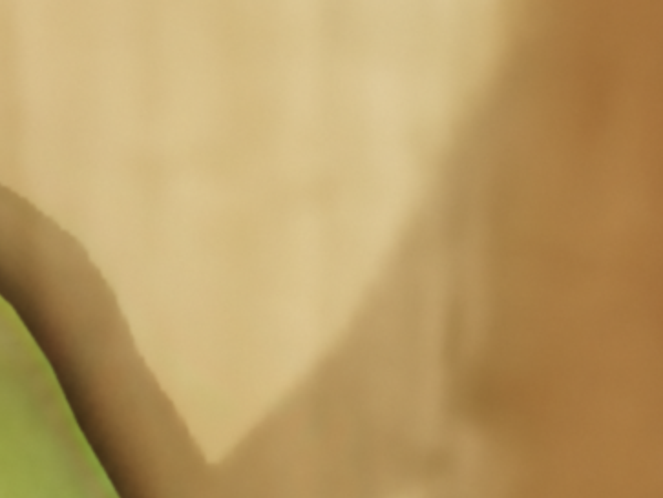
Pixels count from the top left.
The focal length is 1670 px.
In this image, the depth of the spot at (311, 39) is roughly 110 millimeters.
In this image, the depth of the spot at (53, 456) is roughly 108 millimeters.
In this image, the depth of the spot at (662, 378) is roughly 116 millimeters.
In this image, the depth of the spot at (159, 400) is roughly 117 millimeters.
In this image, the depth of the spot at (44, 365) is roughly 109 millimeters.
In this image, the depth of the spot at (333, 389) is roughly 117 millimeters.
